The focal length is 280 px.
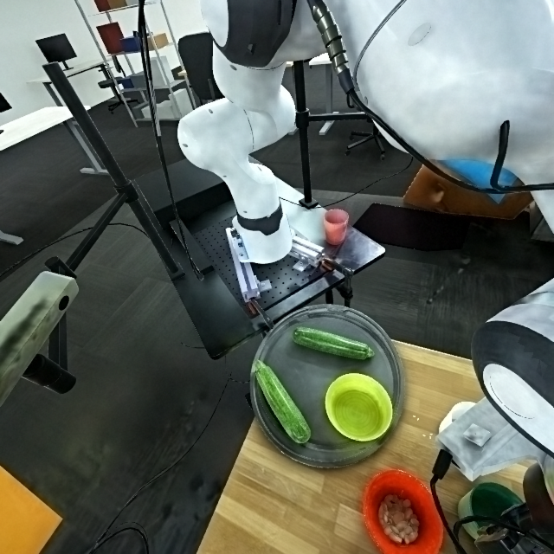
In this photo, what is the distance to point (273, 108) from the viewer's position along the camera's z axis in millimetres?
484

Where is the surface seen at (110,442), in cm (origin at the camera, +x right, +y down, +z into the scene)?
(-78.9, 78.5, 131.4)

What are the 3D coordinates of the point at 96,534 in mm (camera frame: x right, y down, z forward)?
(-709, 1012, 1090)

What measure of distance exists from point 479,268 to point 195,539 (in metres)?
1.956

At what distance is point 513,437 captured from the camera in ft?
0.844

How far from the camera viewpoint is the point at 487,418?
0.901ft

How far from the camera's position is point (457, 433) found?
27.2cm

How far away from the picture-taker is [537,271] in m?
1.606

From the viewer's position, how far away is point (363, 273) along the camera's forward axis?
178.3cm

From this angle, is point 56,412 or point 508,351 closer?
point 508,351

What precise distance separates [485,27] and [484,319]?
5.484 feet

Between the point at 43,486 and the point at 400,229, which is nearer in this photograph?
the point at 43,486

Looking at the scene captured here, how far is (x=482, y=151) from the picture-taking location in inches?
8.16

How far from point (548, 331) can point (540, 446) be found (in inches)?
3.26

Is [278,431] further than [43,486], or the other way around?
[43,486]

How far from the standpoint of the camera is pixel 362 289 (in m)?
1.701

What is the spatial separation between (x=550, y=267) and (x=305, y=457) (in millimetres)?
1930
